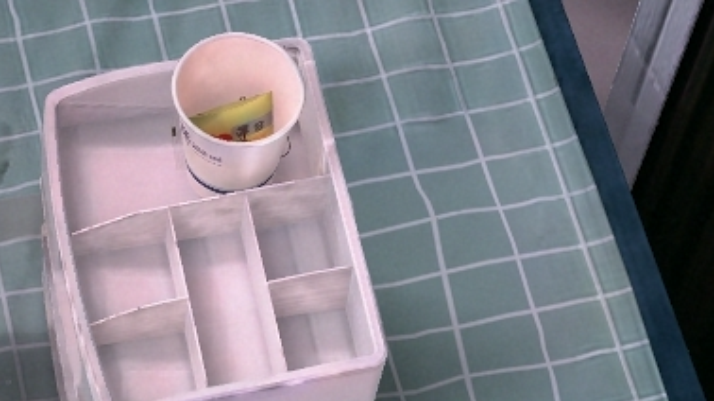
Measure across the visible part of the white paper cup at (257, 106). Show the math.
True size ≈ 7.2 cm
Endpoints: (179, 123), (305, 97)
Size in pixels = √((305 - 179)² + (123 - 97)²) = 129 px
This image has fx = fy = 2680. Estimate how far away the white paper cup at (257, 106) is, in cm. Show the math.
Distance from the camera = focal length × true size / size in pixels = 2680 × 7.2 / 129 = 149.6 cm
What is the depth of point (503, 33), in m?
1.865
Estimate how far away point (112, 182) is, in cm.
156.8
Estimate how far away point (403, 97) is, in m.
1.833
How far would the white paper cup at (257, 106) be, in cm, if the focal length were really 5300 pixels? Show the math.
Distance from the camera = focal length × true size / size in pixels = 5300 × 7.2 / 129 = 295.8 cm
